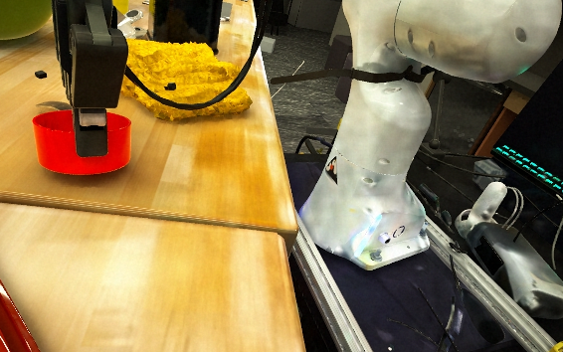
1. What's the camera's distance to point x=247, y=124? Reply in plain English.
I'd estimate 45.6 centimetres.
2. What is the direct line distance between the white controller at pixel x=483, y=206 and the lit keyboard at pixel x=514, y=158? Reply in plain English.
About 25.9 centimetres.
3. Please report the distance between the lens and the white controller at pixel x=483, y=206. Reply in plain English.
66.7 centimetres or so.
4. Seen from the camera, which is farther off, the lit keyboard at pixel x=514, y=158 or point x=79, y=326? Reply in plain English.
The lit keyboard at pixel x=514, y=158.
